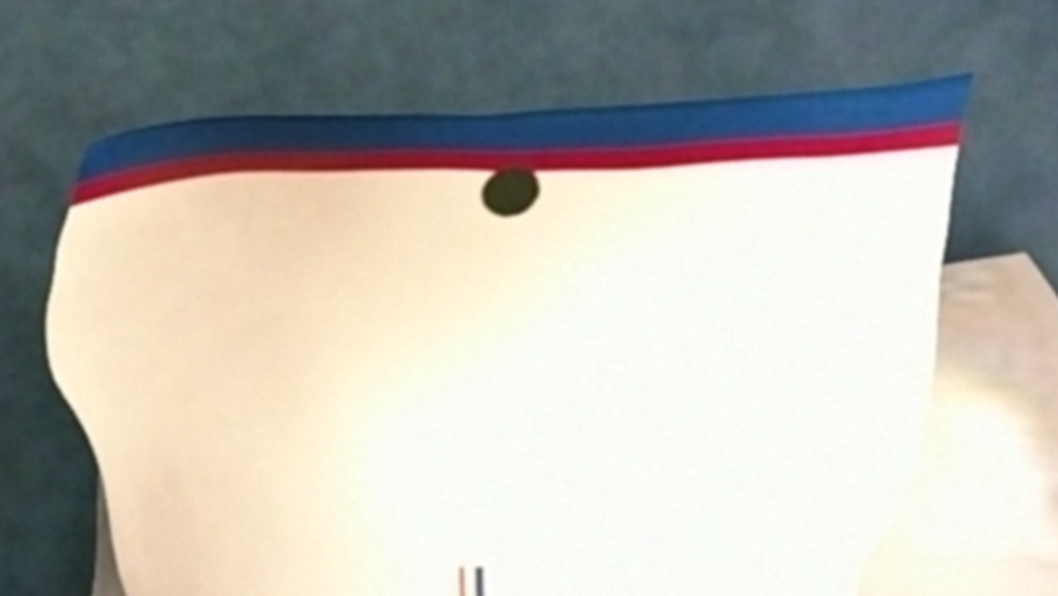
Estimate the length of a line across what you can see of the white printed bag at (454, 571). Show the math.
Actual size: about 9.6 cm
Endpoints: (119, 571), (860, 571)
Apparent size = 860 - 119 = 741 px
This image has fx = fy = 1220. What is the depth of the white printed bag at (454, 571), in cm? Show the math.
Distance from the camera = focal length * actual size / apparent size = 1220 * 9.6 / 741 = 15.8 cm
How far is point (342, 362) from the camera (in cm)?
15.4
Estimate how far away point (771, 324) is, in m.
0.156
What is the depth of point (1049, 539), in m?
0.243
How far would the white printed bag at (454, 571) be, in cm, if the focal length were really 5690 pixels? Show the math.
Distance from the camera = focal length * actual size / apparent size = 5690 * 9.6 / 741 = 73.7 cm
